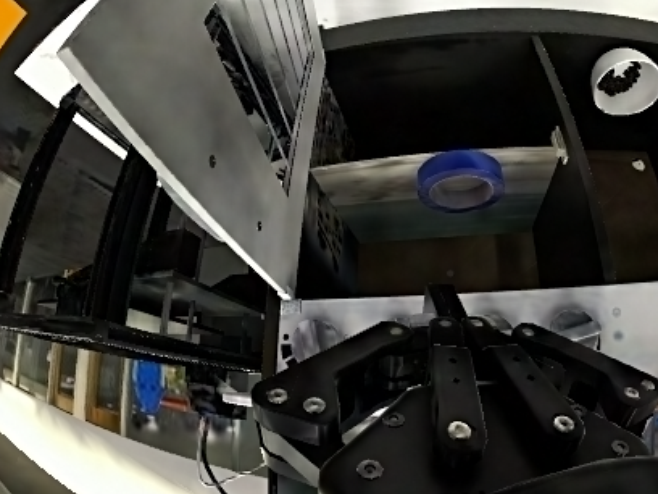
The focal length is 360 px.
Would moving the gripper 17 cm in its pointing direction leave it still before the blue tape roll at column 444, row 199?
yes
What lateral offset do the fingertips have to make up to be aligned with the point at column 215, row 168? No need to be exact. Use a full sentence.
To be in line with the point at column 215, row 168, the fingertips should slide 11 cm left.
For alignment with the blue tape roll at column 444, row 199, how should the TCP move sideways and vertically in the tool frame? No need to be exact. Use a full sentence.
Getting the TCP in line with the blue tape roll at column 444, row 199 takes 6 cm right and 0 cm up.
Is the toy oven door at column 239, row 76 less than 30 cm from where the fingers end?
yes
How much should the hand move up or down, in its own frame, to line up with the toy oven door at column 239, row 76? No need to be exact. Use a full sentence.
The TCP, moving up or down in the gripper's frame to center on the toy oven door at column 239, row 76, needs to go 12 cm up.
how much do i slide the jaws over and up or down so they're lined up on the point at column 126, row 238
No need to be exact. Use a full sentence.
For the TCP to aim directly at the point at column 126, row 238, the required in-plane correction is 26 cm left and 0 cm up.
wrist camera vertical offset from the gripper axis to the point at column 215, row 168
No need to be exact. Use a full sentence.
Viewed through the wrist-mounted camera, the point at column 215, row 168 is displaced vertically from the gripper's boresight by 6 cm up.
